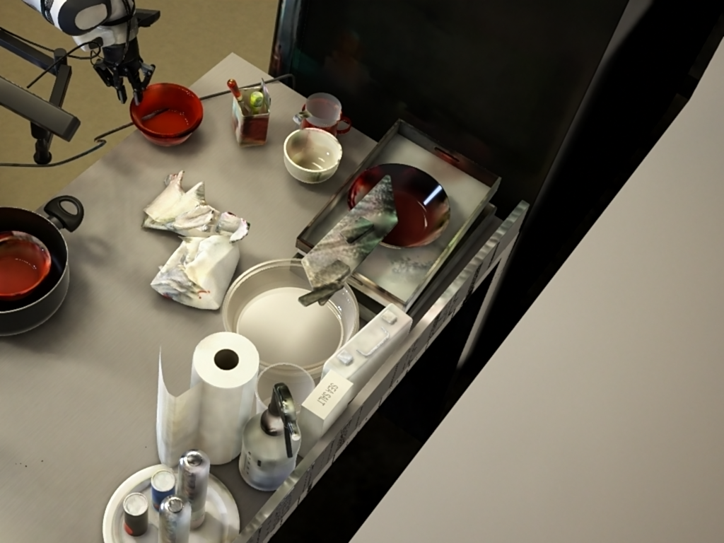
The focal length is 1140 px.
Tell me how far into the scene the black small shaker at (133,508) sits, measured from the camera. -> Roughly 1.90 metres
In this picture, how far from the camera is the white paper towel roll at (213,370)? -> Roughly 1.86 metres
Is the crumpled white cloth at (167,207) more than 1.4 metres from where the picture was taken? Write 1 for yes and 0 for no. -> 1
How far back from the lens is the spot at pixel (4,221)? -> Roughly 2.23 metres
